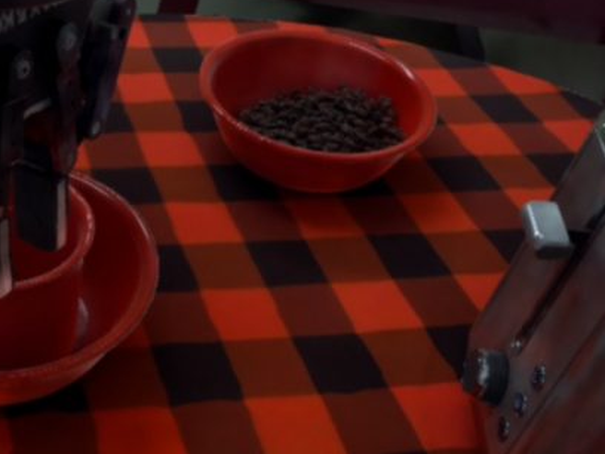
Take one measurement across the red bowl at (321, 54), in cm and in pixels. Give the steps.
True size: about 15.5 cm
Opposite edges: (212, 110), (437, 110)
Size in the image = 437 - 212 = 225 px
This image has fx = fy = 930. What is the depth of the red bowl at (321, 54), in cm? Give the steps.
Depth = focal length * true size / size in the image = 930 * 15.5 / 225 = 64.1 cm
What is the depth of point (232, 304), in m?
0.537
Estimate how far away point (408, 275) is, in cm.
57.1
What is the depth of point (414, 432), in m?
0.473
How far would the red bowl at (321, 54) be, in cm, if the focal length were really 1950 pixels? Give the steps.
Depth = focal length * true size / size in the image = 1950 * 15.5 / 225 = 134.3 cm
